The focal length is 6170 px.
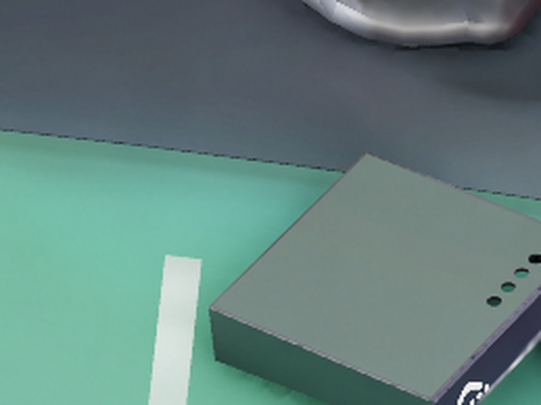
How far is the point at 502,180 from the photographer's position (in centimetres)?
248.5

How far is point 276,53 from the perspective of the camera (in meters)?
2.52

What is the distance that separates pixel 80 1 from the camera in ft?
8.29

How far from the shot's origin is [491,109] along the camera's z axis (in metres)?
2.51

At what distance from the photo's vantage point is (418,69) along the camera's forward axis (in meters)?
2.52

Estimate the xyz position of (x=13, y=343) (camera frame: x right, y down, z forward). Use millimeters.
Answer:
(-100, 55, 2404)

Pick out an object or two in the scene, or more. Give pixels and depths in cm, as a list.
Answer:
- housing [383, 293]: 238.5 cm

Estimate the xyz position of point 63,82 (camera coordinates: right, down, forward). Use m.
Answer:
(-0.084, -0.049, 2.497)

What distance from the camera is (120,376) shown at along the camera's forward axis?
94.41 inches

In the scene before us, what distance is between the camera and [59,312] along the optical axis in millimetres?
2417

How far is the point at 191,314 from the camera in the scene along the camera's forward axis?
2.42 m
